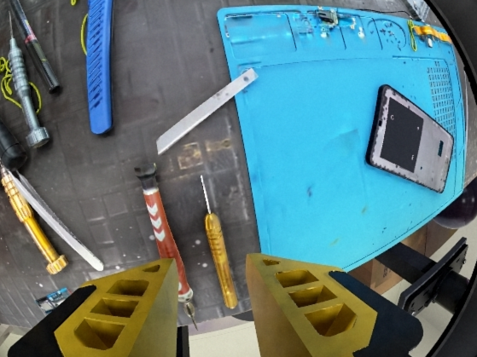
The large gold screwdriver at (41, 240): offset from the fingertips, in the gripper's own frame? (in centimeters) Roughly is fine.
left 13 cm / down 3 cm / forward 4 cm

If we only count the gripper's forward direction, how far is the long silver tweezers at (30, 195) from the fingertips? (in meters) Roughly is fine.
0.05 m

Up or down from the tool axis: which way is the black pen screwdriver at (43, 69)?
up

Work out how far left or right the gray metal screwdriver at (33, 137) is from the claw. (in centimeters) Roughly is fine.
left 12 cm

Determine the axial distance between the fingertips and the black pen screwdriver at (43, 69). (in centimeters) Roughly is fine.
7 cm

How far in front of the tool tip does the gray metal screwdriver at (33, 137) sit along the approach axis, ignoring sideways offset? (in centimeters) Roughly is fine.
6 cm

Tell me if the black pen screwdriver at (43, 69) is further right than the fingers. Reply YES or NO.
NO

